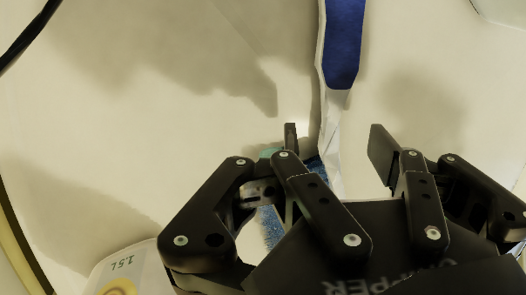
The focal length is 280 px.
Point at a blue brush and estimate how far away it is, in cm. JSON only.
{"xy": [333, 9], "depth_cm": 14.9}
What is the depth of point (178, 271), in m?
0.072
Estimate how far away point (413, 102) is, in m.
0.203
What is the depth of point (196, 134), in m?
0.186
